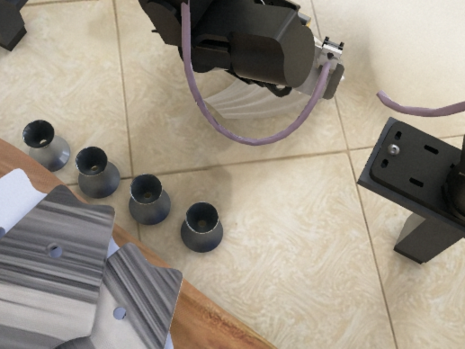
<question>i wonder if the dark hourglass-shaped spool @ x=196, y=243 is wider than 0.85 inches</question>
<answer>yep</answer>
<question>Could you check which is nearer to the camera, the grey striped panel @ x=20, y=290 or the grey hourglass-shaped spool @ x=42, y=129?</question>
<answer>the grey striped panel</answer>
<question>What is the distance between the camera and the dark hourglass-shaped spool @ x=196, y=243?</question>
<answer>approximately 29.5 inches</answer>
